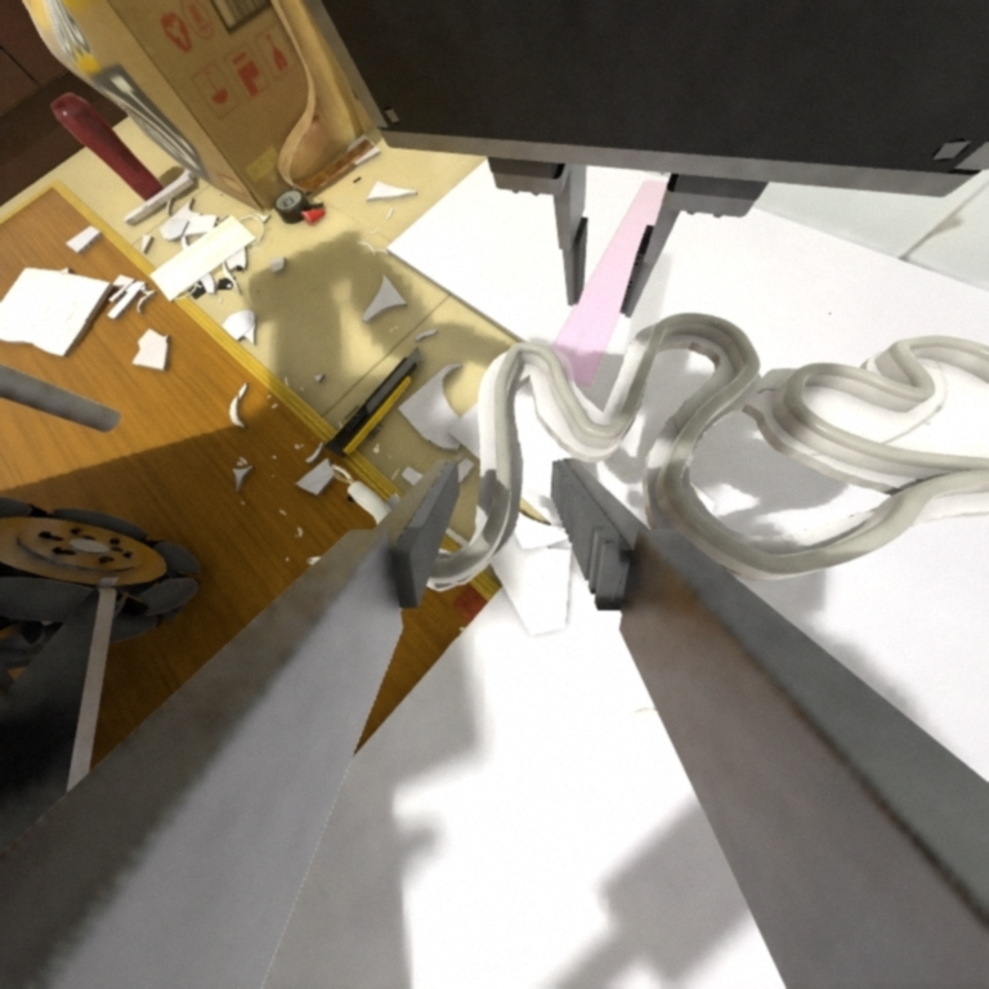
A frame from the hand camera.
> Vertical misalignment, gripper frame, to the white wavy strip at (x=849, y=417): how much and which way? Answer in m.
Up: 0.014 meters
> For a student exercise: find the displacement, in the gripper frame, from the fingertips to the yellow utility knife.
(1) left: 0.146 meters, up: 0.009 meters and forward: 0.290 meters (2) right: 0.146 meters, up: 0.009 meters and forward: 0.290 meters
1
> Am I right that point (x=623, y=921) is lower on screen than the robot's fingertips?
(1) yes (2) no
1
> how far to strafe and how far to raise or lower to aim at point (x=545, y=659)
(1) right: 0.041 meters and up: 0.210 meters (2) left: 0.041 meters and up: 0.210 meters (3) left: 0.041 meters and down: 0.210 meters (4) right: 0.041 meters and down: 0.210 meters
4
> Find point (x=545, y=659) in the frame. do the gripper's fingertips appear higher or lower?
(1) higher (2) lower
1
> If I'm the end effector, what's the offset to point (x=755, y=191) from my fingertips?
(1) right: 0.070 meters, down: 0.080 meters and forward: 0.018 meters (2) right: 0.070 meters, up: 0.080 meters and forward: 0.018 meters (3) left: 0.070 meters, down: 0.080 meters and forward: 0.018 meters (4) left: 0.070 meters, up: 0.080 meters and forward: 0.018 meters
2
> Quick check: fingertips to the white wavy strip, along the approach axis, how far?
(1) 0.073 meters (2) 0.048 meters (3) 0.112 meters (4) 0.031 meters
2
